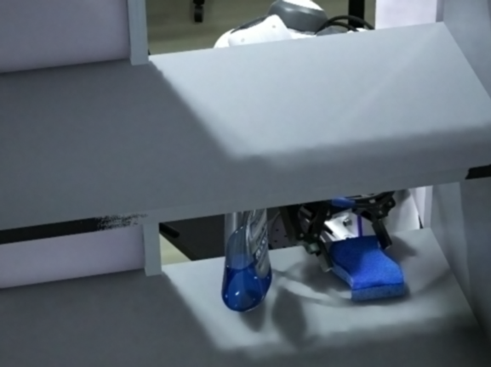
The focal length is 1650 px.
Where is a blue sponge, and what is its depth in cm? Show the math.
Location: (379, 278)
Edge pixels: (332, 271), (396, 263)
Apparent span = √((396 − 332)² + (271 − 263)²) = 64 px
Real span ≈ 8.4 cm
Depth = focal length × real span ÷ apparent span = 1650 × 8.4 ÷ 64 = 216.6 cm
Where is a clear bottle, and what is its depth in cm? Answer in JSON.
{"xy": [247, 293], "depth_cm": 205.6}
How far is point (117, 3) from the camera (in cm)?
190.8
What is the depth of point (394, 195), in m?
3.009
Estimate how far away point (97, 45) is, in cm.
193.4
